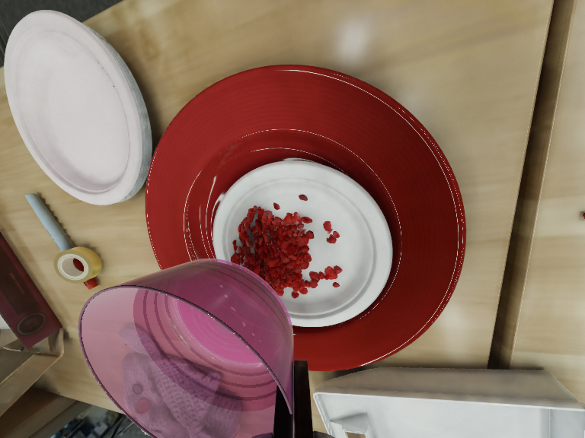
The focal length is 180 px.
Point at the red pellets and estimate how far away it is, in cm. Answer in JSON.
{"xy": [266, 258], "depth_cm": 16.2}
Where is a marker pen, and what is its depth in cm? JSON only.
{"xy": [61, 236], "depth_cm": 24.3}
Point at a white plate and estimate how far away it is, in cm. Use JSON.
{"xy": [64, 70], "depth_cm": 16.5}
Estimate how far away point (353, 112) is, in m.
0.112
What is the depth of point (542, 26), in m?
0.099
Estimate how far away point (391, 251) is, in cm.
13.6
